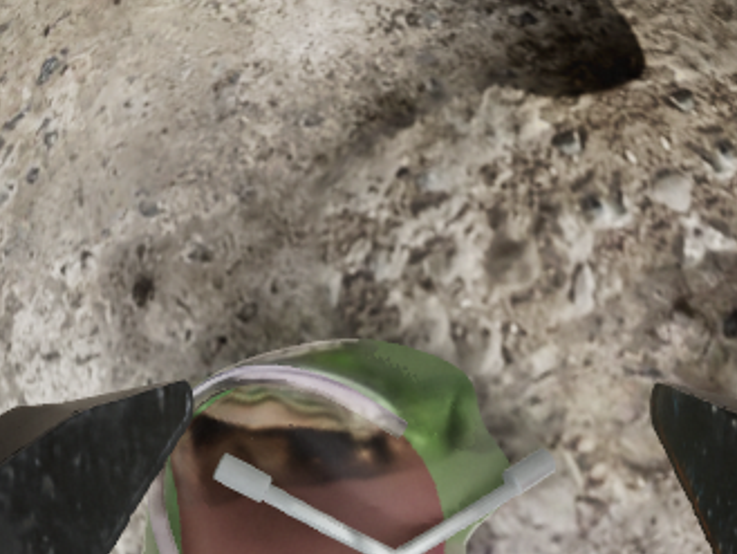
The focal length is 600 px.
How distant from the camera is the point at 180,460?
20.6 cm

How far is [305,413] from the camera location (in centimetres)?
21.6

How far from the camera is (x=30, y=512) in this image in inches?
2.23

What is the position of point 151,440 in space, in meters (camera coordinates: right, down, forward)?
(-0.035, 0.025, 0.087)

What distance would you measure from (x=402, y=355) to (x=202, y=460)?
0.328ft

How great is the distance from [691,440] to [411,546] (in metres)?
0.171

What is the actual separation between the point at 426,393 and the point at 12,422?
19.8cm

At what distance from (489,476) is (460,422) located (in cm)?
2.7

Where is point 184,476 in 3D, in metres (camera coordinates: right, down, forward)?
(-0.071, 0.073, 0.209)

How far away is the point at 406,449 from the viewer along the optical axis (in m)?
0.226

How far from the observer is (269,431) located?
0.219 metres

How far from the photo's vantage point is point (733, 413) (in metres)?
0.060

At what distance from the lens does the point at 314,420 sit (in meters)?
0.217

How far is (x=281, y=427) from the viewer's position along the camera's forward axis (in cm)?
21.7

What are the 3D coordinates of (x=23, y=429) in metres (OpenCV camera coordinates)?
(-0.043, 0.017, 0.063)

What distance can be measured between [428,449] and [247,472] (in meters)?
0.073

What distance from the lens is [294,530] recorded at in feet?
0.753
